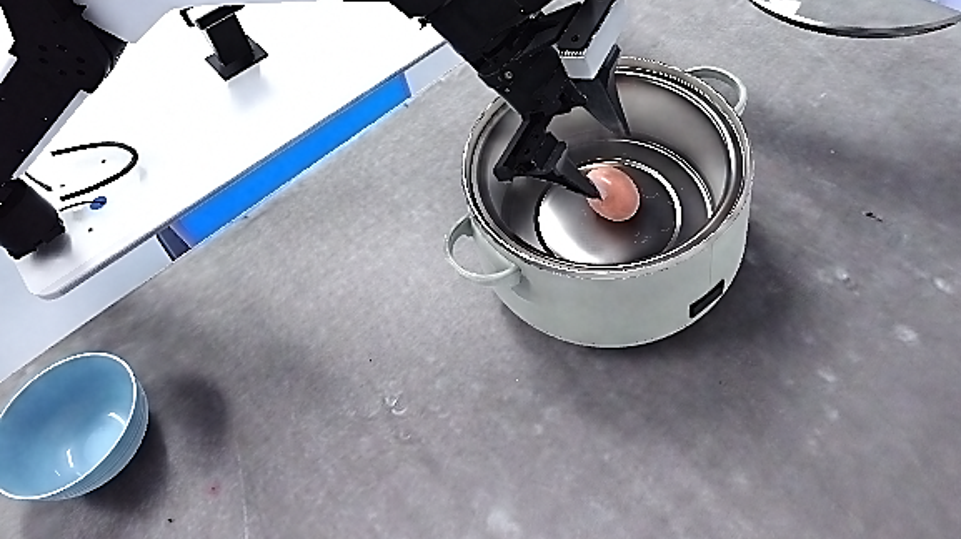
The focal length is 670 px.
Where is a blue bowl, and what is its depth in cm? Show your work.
Position in the image: (70, 448)
Edge pixels: (74, 356), (74, 497)
Size in the image = 497 - 356 = 141 px
Actual size ≈ 11.7 cm
Depth = focal length · actual size / size in the image = 670 · 11.7 / 141 = 55.6 cm
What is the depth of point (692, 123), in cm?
60.4
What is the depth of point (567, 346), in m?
0.59
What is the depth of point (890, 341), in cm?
55.9
